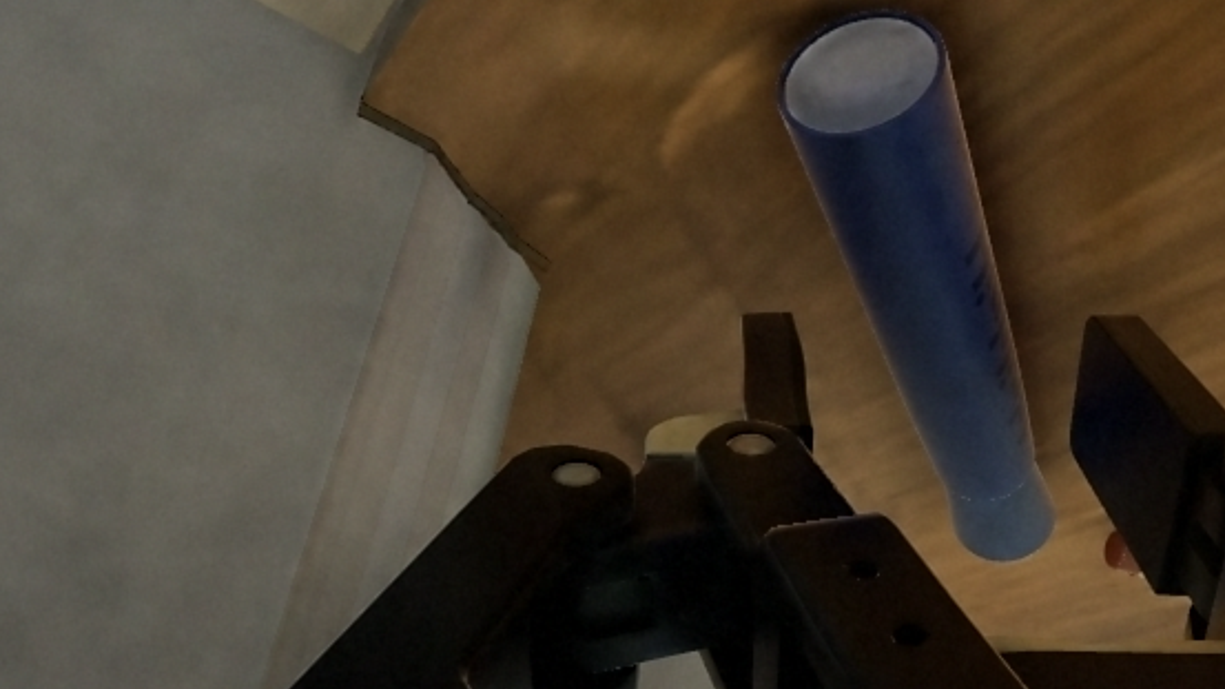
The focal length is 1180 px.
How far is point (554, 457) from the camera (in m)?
0.122
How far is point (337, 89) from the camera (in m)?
0.159
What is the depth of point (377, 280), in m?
0.152
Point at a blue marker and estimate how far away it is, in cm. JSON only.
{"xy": [933, 271], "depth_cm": 14.2}
